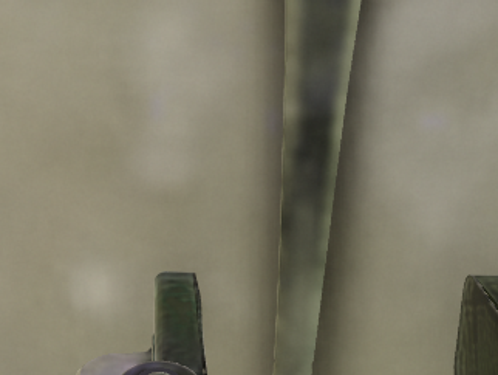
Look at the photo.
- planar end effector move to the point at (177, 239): left by 2.6 centimeters, then up by 0.3 centimeters
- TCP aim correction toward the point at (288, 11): left by 0.6 centimeters, then up by 5.2 centimeters
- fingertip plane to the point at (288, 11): 2.5 centimeters
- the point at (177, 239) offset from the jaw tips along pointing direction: 3.1 centimeters
